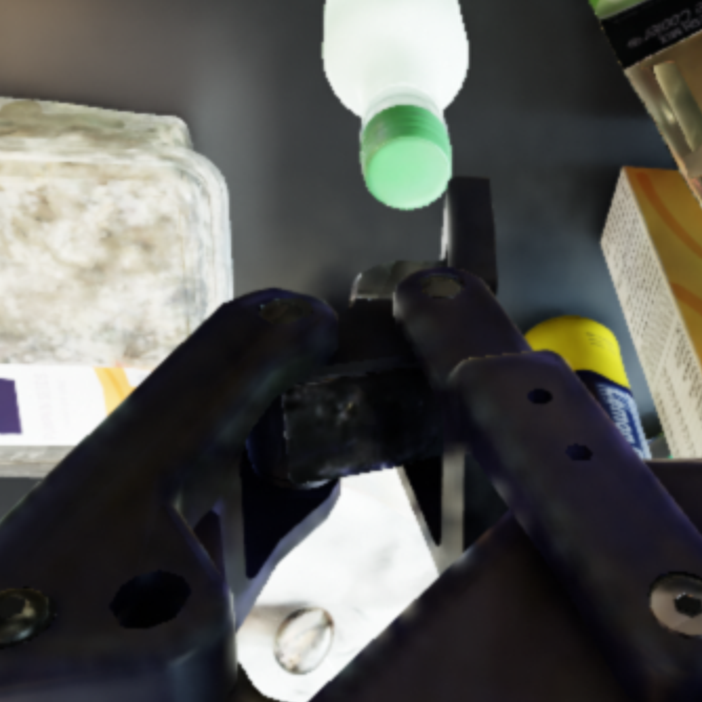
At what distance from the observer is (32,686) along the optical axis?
78mm

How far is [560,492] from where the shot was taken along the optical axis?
86 millimetres

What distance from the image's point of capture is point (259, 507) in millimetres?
128

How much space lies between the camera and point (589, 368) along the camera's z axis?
509 millimetres

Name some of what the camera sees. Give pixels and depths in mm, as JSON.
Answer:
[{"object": "white bottle", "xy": [400, 38], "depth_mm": 311}]

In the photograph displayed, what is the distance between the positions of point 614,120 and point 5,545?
16.46 inches

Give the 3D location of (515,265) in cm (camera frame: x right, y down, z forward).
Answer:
(8.4, -4.3, 51.8)

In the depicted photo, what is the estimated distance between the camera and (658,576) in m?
0.08

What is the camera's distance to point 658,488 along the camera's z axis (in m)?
0.09

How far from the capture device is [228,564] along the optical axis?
0.11 m

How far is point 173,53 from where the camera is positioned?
1.431 ft

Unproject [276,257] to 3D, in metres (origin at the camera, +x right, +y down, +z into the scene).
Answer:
(-0.035, -0.047, 0.512)
